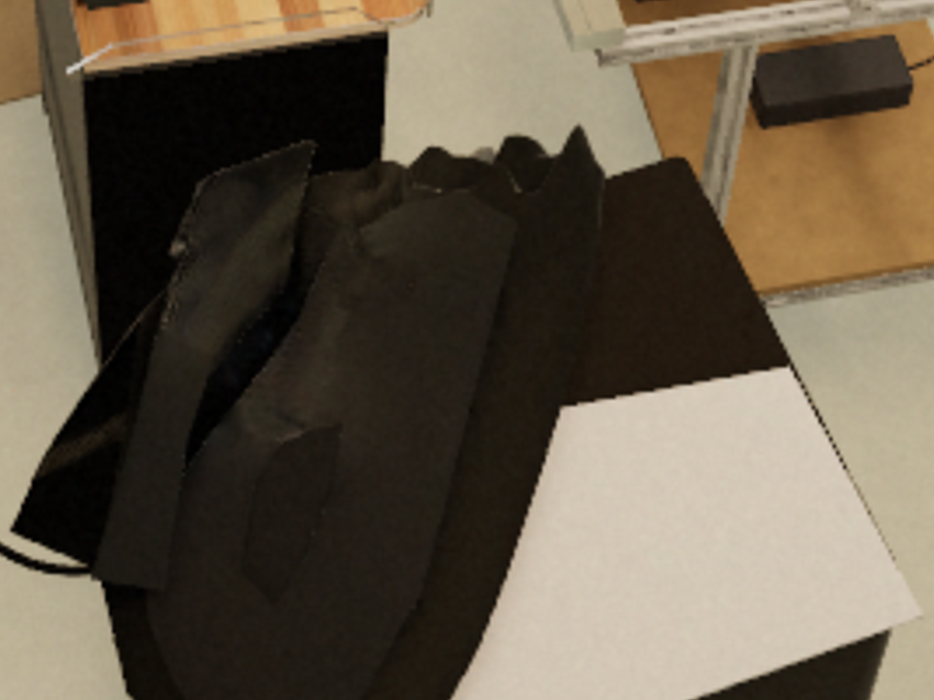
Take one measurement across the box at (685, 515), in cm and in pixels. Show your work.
Physical size ≈ 26.5 cm
Edge pixels: (542, 465), (912, 594)
Apparent size = √((912 − 542)² + (594 − 465)²) = 392 px
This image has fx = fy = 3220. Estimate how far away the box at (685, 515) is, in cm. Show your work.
Distance = focal length × physical size / apparent size = 3220 × 26.5 / 392 = 217.7 cm
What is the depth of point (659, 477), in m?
2.202
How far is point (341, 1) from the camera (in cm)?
237.4
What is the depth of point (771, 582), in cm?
215.9
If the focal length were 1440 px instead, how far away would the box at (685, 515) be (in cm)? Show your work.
Distance = focal length × physical size / apparent size = 1440 × 26.5 / 392 = 97.3 cm
